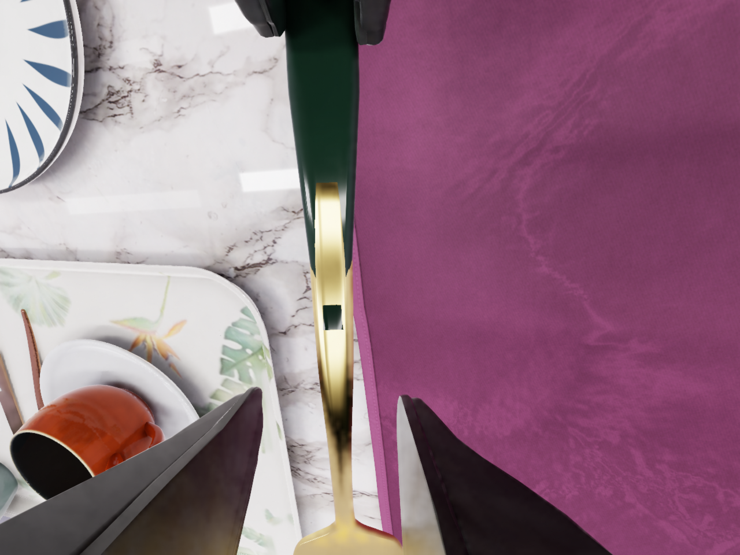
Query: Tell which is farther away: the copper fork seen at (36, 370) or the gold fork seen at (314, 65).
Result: the copper fork
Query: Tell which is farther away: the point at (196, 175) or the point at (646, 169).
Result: the point at (196, 175)
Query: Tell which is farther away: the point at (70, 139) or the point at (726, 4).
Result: the point at (70, 139)
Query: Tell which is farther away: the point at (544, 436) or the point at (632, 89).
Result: the point at (544, 436)
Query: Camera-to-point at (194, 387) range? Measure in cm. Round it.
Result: roughly 29 centimetres
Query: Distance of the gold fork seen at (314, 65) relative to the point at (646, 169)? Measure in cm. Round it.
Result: roughly 16 centimetres
